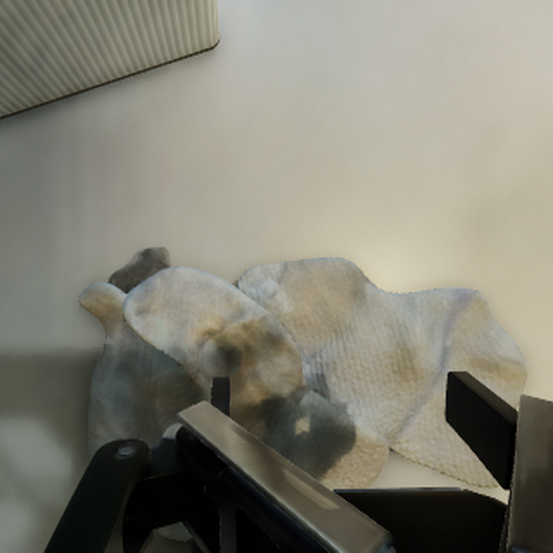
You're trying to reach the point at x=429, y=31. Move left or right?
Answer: Right.
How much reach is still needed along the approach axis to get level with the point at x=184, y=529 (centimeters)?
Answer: 4.9 cm.
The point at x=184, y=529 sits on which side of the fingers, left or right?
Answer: Left.
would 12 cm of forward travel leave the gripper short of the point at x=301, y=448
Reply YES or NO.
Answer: NO.
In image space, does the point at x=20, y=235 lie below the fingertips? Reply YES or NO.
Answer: NO.
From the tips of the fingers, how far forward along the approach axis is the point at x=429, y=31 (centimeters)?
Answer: 20.4 cm.
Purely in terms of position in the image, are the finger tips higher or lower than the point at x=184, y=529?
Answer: Higher.
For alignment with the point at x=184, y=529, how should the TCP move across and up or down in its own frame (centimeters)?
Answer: Left by 7.9 cm, down by 12.4 cm.
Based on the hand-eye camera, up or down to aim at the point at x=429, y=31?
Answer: Up.
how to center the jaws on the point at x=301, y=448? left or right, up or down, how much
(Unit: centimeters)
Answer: Left by 0.5 cm, down by 7.9 cm.
